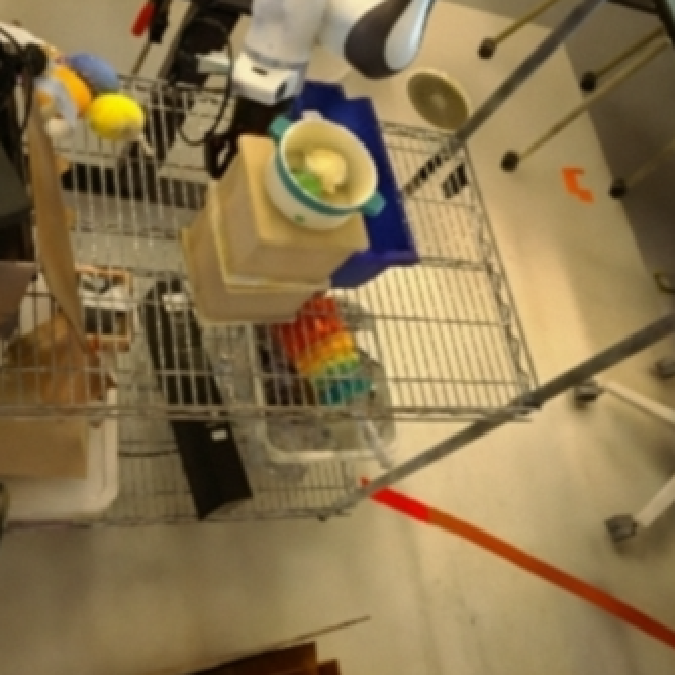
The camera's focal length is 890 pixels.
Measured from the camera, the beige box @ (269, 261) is 1.09 m away.
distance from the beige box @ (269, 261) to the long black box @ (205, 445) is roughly 0.65 m
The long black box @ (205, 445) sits 1.64 m from the camera.
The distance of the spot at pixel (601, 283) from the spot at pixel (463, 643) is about 1.26 m.
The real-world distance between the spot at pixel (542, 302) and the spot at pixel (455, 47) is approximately 0.95 m.
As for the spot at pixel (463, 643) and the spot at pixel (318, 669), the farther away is the spot at pixel (463, 643).
